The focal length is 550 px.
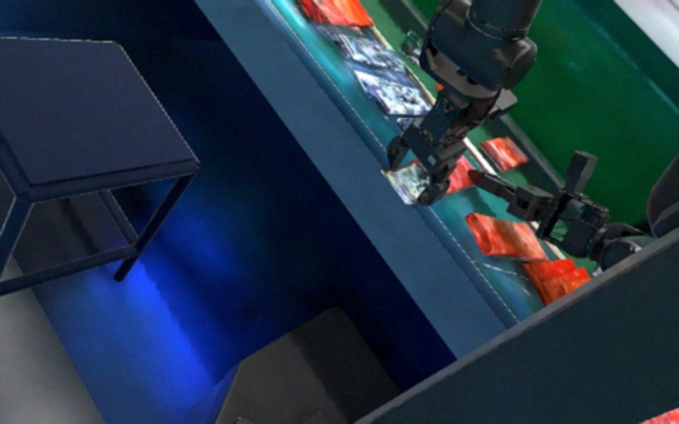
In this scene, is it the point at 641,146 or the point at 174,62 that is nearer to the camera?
the point at 641,146

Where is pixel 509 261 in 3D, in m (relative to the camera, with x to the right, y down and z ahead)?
(0.329, 0.096, 1.071)

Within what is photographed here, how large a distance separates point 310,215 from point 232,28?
1.004 meters

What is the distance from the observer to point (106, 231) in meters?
1.436

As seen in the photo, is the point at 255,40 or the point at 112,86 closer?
the point at 112,86

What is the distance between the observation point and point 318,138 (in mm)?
2311

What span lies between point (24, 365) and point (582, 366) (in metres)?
1.056

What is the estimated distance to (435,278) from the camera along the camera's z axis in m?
2.202

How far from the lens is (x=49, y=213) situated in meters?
1.369

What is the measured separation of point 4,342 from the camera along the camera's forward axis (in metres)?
1.135

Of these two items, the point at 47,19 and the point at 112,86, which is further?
the point at 47,19

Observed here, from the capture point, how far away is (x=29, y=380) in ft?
3.675

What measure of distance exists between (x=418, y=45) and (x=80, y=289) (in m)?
1.052

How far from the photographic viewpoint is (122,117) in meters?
1.056

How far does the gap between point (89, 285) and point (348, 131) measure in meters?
1.434

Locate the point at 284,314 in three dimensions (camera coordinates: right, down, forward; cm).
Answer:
(-16.1, 30.1, 162.4)

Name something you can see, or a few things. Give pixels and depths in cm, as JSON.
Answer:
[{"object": "orange-red sleeve", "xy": [486, 235], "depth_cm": 107.5}, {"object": "red streaked sleeve", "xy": [499, 154], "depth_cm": 133.5}]

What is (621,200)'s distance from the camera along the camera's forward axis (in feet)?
4.814
